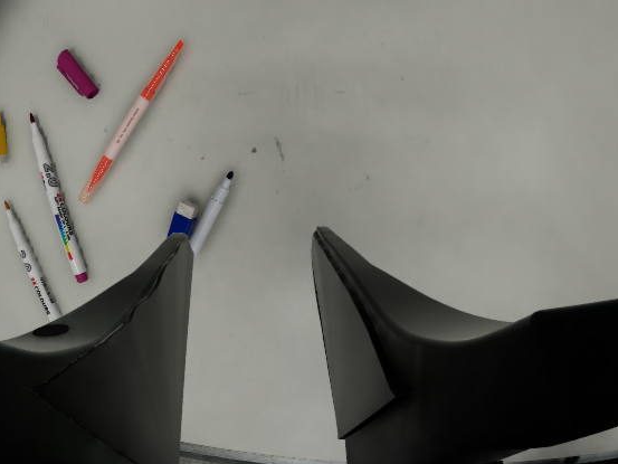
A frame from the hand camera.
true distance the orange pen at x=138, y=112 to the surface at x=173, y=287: 21 cm
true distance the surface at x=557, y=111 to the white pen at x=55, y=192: 35 cm
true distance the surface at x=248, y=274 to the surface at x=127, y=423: 24 cm
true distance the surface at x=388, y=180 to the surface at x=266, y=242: 9 cm
